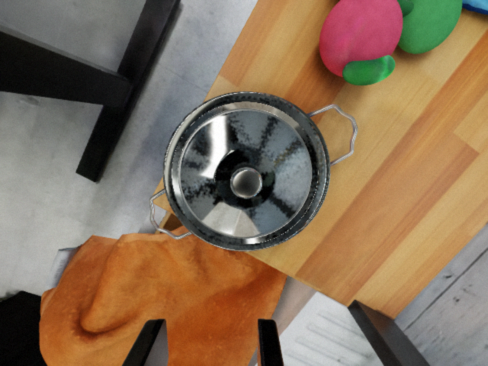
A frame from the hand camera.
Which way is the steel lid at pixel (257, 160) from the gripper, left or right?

Right

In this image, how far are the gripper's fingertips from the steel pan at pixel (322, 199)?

About 94 mm

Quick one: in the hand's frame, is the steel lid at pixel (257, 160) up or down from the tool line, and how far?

Up: 68 mm

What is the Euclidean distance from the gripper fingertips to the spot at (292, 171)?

About 91 mm

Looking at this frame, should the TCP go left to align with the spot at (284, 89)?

Nope

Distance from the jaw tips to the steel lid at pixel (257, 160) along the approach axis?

About 50 mm

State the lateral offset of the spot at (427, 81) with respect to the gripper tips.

Right: 140 mm

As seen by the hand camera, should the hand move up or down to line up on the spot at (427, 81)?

Up

